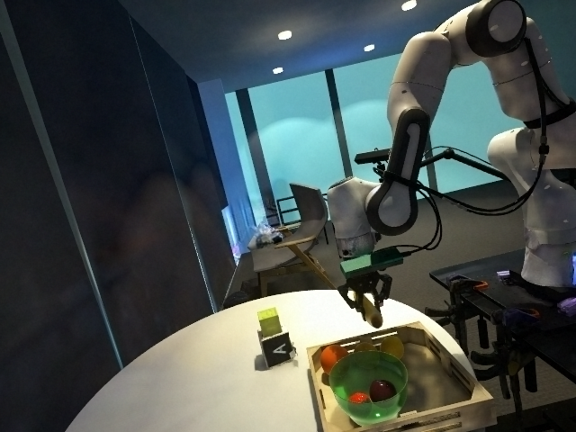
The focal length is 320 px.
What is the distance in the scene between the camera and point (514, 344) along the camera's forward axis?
766 mm

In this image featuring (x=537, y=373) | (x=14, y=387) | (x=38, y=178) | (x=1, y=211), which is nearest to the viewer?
(x=14, y=387)

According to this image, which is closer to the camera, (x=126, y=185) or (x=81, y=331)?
(x=81, y=331)

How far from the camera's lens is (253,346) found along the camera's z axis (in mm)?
989

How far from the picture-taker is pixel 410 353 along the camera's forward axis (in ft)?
2.597

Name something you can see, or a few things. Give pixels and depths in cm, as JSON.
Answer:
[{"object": "yellow banana", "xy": [371, 310], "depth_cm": 80.1}, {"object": "green cube", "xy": [270, 326], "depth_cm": 87.1}]

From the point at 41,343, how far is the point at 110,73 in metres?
1.549

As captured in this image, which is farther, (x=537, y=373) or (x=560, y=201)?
(x=537, y=373)

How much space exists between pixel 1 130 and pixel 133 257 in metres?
0.818

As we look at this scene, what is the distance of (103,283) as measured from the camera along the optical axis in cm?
135.7

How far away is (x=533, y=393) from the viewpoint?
147.1 cm

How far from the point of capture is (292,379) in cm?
80.4

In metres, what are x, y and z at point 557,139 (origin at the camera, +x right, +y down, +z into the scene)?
(0.582, -0.164, 0.700)

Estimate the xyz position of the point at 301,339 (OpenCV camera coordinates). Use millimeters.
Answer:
(39, 370, 969)

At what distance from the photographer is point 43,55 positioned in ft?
4.288

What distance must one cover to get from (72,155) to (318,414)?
1347 mm

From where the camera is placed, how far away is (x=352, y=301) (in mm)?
805

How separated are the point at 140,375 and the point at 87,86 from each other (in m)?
1.394
